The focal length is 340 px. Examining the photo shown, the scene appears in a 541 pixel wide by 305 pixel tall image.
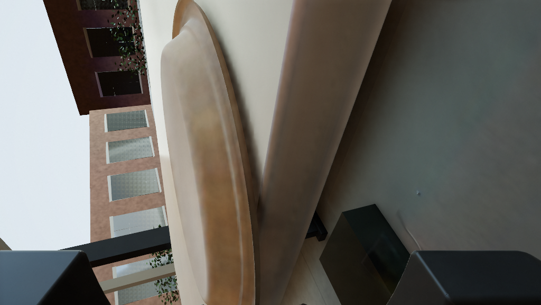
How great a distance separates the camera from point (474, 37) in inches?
32.67

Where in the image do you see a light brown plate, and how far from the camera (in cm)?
(215, 169), 15.3 cm

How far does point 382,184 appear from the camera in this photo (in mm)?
1246

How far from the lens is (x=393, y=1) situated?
105.5 centimetres

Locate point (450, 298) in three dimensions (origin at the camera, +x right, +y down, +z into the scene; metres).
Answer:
(0.023, 0.019, 0.043)

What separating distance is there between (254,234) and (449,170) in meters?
0.97

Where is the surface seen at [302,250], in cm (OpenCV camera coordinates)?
(19.5, 59.8, 205.9)

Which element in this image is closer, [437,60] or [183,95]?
[183,95]

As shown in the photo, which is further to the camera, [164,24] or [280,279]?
[164,24]

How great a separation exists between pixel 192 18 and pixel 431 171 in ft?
3.23

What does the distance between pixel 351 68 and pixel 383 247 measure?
3.875 ft

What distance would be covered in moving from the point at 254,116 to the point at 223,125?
27 mm

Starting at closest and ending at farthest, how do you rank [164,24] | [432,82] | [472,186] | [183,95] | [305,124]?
1. [305,124]
2. [183,95]
3. [164,24]
4. [472,186]
5. [432,82]

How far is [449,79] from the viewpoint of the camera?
912mm

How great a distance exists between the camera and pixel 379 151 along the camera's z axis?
48.67 inches

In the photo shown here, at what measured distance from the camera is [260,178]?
135 mm

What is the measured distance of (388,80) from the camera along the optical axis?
1.13 meters

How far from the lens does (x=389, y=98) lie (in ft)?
3.75
